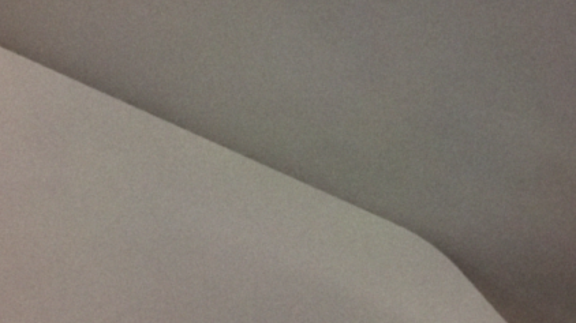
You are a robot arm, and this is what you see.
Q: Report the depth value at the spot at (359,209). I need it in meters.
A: Roughly 0.387 m.
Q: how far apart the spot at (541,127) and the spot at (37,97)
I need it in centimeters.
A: Straight line: 15.2 cm.
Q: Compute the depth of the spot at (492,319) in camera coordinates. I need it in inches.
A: 14.8 in or so.
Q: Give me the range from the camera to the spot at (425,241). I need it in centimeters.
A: I'd say 38.6 cm.
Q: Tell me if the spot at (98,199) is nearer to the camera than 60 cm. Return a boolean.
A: true
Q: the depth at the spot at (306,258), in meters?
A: 0.368 m, roughly.
